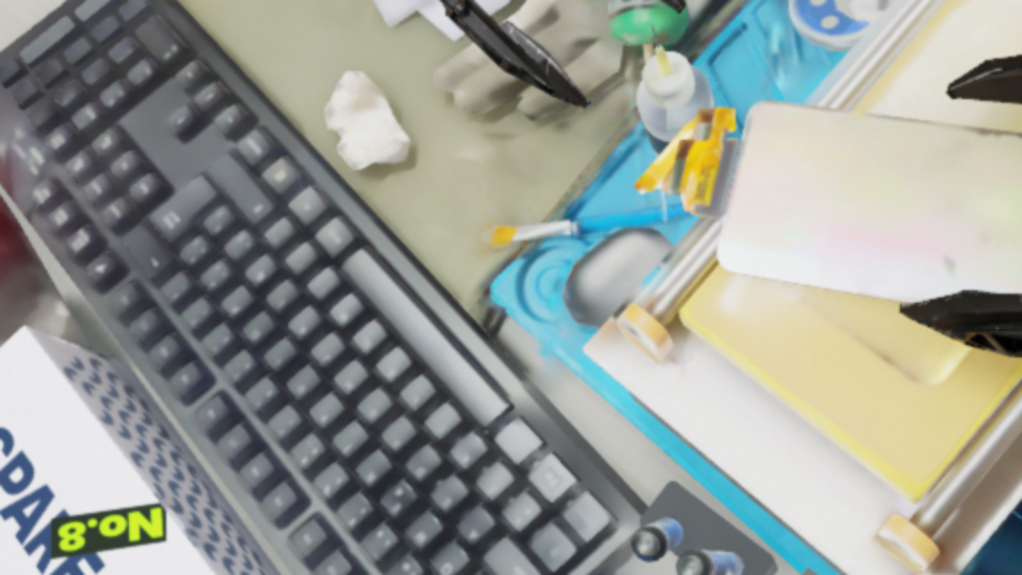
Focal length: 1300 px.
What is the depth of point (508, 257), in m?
0.652
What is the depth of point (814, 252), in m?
0.492
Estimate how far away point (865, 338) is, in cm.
48.0
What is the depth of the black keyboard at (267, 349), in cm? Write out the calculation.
Real size ≈ 14.1 cm
Endpoints: (177, 420), (404, 243)
Apparent size = sqrt((404 - 177)^2 + (420 - 243)^2) = 288 px
Distance from the camera = focal length * real size / apparent size = 1300 * 14.1 / 288 = 63.6 cm
